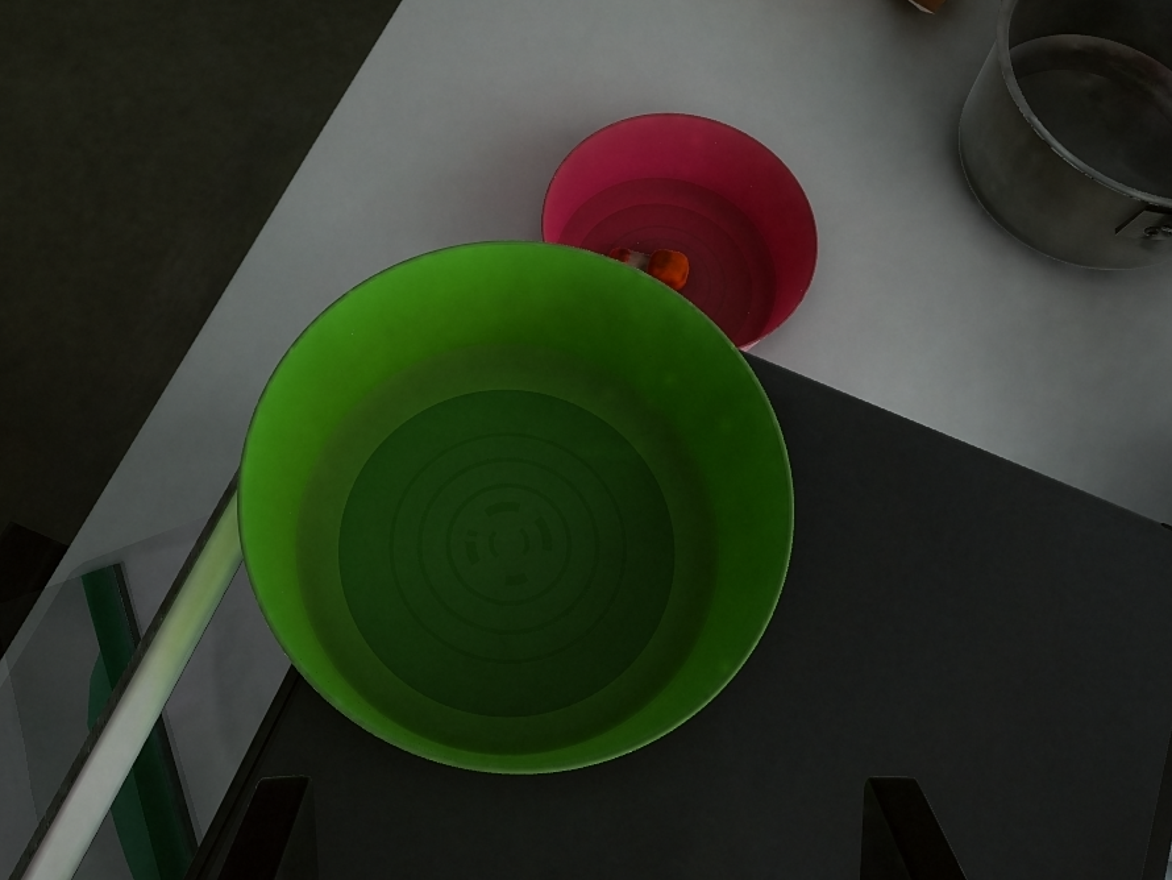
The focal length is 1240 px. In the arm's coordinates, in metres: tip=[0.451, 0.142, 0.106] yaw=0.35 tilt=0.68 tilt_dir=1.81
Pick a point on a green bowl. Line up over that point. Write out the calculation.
Green bowl: at (677, 592)
Where the gripper would land: (537, 836)
Gap right in the picture ≈ 0.035 m
Gap up in the picture ≈ 0.058 m
Picture right, in the arm's axes = (cos(yaw), sin(yaw)) = (cos(0.35), sin(0.35)) = (0.939, 0.343)
Picture up, in the arm's axes = (-sin(yaw), cos(yaw)) = (-0.343, 0.939)
Move = gap right × picture right + gap up × picture up = 0.035 × (0.939, 0.343) + 0.058 × (-0.343, 0.939) = (0.013, 0.066) m
Goal = tip + move = (0.451, 0.142) + (0.013, 0.066) = (0.464, 0.208) m
Length of the move = √(0.013² + 0.066²) = 0.067 m
Lined up before moving (within 0.02 m)? 0.067 ≥ 0.02, so no
